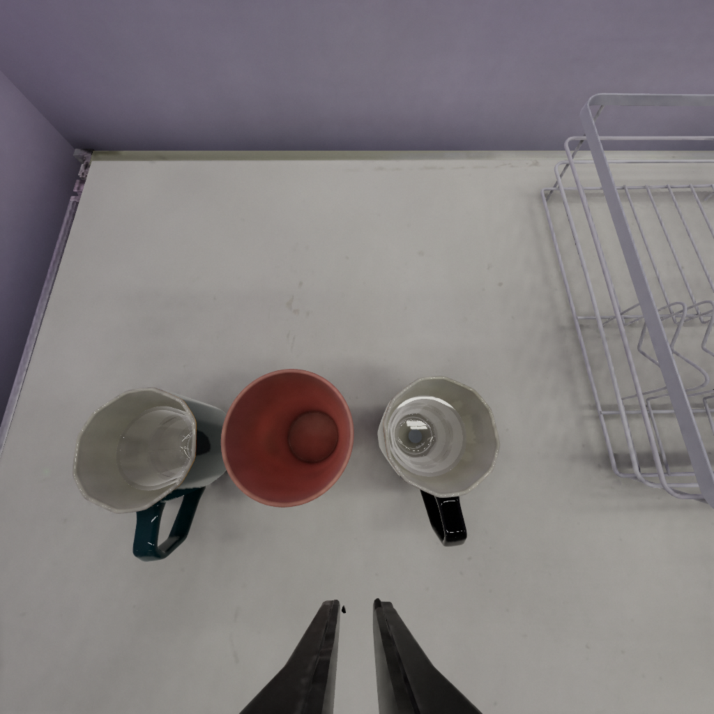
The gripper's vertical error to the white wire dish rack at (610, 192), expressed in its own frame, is 0.172 meters up.
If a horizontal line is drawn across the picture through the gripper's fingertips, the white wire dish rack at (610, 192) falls above it.
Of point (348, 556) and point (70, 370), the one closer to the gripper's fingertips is point (348, 556).
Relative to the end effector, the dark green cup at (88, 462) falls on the left.
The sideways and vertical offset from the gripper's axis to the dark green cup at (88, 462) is 0.192 meters left and 0.032 meters down.
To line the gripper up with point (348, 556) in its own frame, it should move 0.009 meters left and 0.169 meters down.
